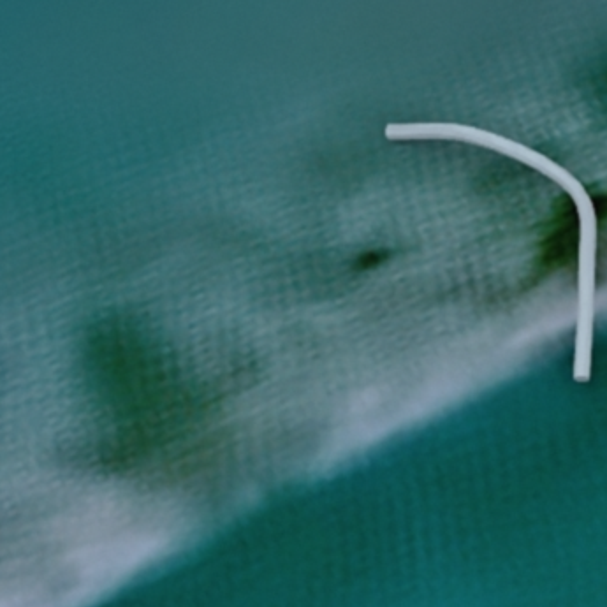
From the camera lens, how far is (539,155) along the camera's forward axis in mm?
413

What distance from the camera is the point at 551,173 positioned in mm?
412

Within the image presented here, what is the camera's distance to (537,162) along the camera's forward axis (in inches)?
16.26

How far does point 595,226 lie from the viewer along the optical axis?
40.6cm

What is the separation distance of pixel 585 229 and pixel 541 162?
0.044 feet

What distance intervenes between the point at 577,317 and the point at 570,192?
22mm

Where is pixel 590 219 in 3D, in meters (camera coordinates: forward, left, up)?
(0.406, -0.037, 0.011)

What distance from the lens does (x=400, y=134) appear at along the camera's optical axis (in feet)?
1.378

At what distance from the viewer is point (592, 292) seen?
398 mm

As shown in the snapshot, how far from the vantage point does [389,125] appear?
421 millimetres

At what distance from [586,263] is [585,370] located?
0.015m

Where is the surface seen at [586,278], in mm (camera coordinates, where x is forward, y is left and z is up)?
(399, -36, 3)

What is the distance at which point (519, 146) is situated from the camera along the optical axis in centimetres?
41.4

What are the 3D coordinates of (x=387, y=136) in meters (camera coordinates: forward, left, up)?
(0.421, -0.011, 0.022)

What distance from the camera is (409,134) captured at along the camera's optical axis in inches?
16.51
